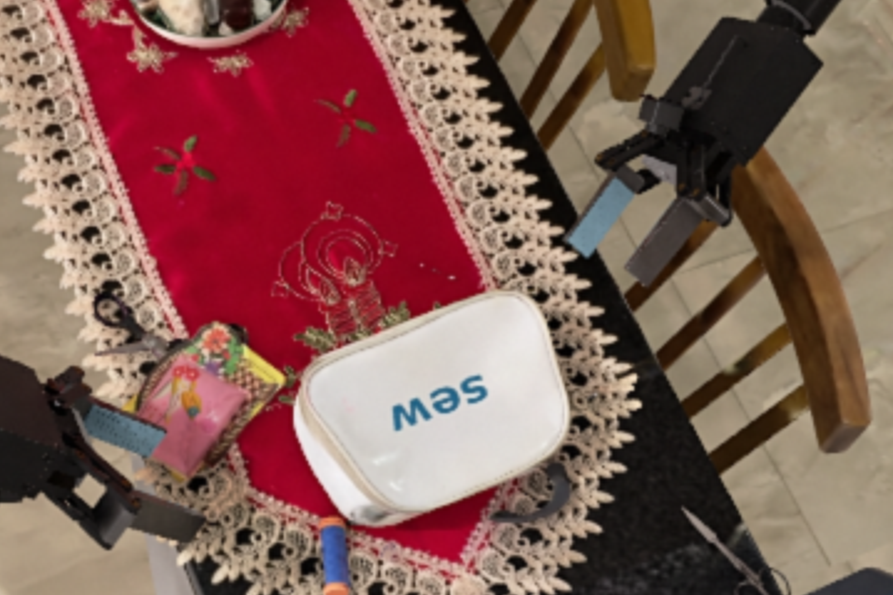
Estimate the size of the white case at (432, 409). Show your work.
True size ≈ 19.9 cm
Endpoints: (306, 459), (557, 362)
Size in the image = √((557 − 306)² + (459 − 362)²) = 269 px
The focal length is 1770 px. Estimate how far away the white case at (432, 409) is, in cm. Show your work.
Depth = focal length × true size ÷ size in the image = 1770 × 19.9 ÷ 269 = 130.9 cm
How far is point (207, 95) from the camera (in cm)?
148.6
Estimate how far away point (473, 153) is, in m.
1.480
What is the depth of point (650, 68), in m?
1.723
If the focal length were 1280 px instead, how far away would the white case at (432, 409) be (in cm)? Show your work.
Depth = focal length × true size ÷ size in the image = 1280 × 19.9 ÷ 269 = 94.7 cm
